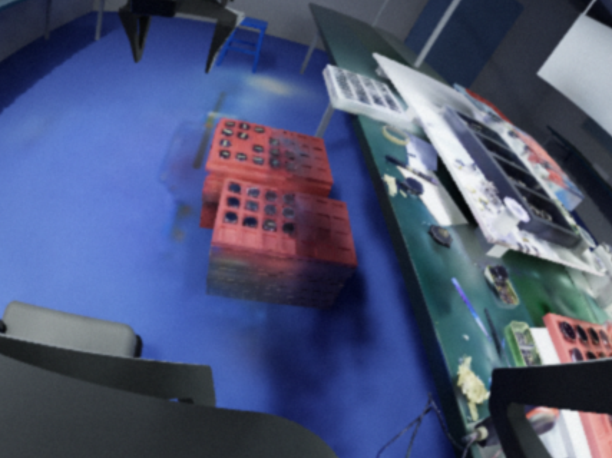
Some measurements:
(1) how far away is pixel (416,140) from the camera in this shot
Solution: 91.5 centimeters.
(2) Calculate the distance from the black sorting tray seen at (558,232) to the paper sheet seen at (429,153).
Solution: 41.7 centimeters.
(3) Work out whether pixel (245,312) or the paper sheet seen at (429,153) is the more distant one.
Solution: Pixel (245,312).
(4) Which one's nearer, pixel (171,179) or the white sheet seen at (434,199)?
Solution: The white sheet seen at (434,199).
